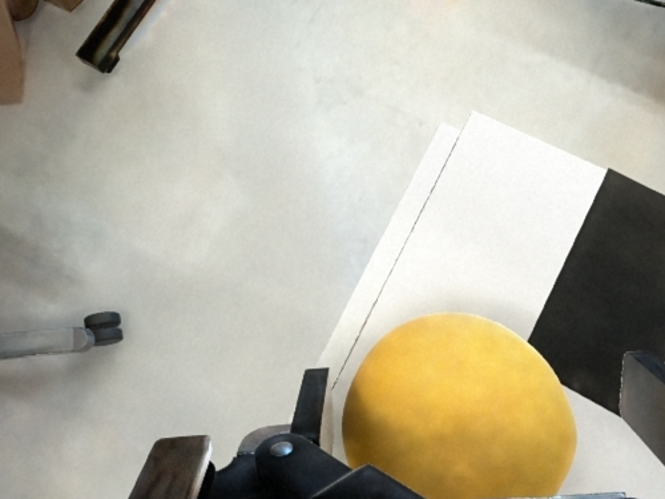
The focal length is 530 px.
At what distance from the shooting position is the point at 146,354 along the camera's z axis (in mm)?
1035

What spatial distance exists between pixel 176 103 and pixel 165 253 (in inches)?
12.80

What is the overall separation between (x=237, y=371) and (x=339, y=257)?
29.0 centimetres

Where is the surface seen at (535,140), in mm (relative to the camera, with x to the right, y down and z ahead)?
(82, -44, 210)

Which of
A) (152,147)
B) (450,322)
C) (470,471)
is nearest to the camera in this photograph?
(470,471)

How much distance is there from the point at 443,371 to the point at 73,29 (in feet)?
4.417

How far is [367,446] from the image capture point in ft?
0.438

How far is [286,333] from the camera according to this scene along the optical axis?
1.025 metres

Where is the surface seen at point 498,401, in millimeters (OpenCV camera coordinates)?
(40, 37, 123)

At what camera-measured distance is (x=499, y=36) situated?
116.5 cm

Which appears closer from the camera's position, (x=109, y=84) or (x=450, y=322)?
(x=450, y=322)

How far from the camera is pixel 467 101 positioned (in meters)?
1.128

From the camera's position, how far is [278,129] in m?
1.142

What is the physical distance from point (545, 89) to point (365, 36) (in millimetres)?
408

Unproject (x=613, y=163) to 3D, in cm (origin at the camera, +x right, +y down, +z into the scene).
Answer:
(58.7, -18.0, 106.6)

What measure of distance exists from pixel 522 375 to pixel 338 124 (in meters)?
1.049

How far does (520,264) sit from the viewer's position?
197 millimetres

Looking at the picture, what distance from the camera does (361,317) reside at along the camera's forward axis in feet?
0.636

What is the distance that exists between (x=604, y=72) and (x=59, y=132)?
115.5cm

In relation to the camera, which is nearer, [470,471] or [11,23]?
[470,471]

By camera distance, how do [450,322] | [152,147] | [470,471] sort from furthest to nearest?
[152,147], [450,322], [470,471]

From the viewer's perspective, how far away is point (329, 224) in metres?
1.077
